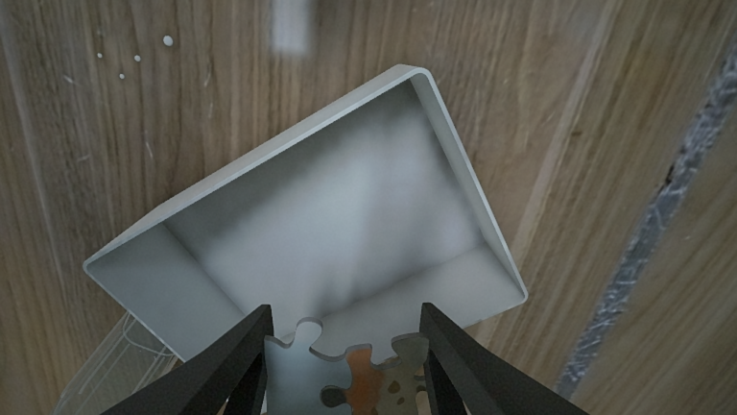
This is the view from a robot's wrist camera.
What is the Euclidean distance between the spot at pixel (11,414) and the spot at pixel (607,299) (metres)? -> Approximately 0.460 m.
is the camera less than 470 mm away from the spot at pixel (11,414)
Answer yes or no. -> Yes.
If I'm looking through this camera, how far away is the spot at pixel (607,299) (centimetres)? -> Approximately 23.7 cm.
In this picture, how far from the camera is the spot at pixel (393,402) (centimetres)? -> Approximately 11.4 cm.
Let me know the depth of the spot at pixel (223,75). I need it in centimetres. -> Approximately 17.0 cm.
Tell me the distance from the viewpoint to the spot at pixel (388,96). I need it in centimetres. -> Approximately 17.0 cm.
